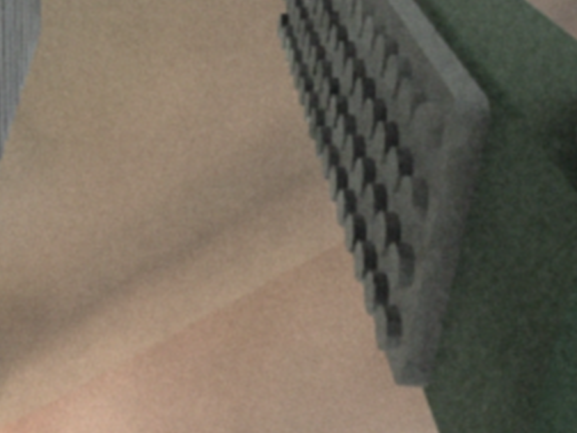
The actual distance between the spot at column 291, row 298 and the spot at column 33, row 14 is close to 10 centimeters.
The scene depth at the spot at column 307, row 111 is 10 centimeters.
Out of the spot at column 511, row 248 and the spot at column 291, row 298, closest to the camera is the spot at column 511, row 248.
The Euclidean distance from the spot at column 566, row 42 to the spot at column 307, row 111 measures 4 centimeters.
The range from the camera to the spot at column 566, row 42 is 7 centimeters.
The spot at column 33, row 14 sits deeper in the scene than the spot at column 344, row 40, by 2 centimeters.
Measured from the camera, the spot at column 415, row 177 is 6 centimeters away.
Measured point to point, the spot at column 511, row 248 and the spot at column 415, row 177 are 1 centimeter apart.
